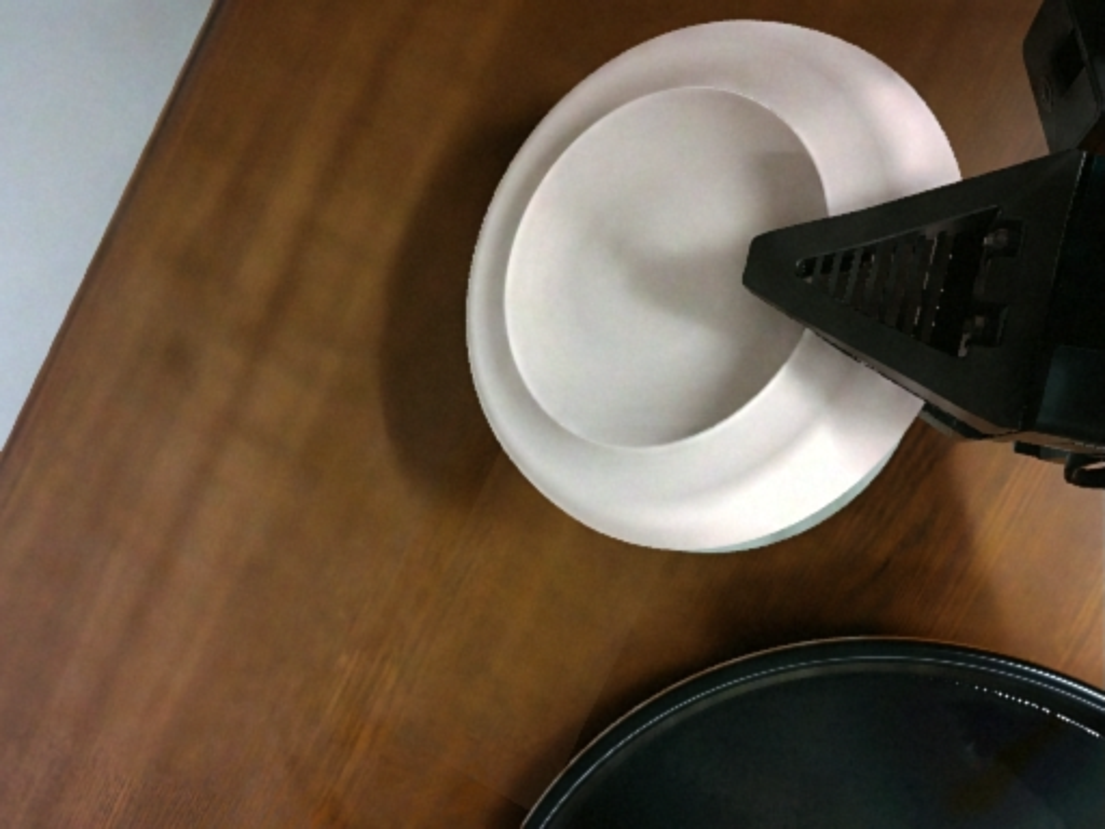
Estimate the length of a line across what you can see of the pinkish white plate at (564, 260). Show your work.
True span ~ 17.0 cm
Opposite edges: (662, 548), (748, 19)
Span in pixels = sqrt((748 - 662)**2 + (548 - 19)**2) = 536 px
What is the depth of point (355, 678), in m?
0.375
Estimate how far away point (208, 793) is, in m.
0.385
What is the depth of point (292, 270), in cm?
38.7
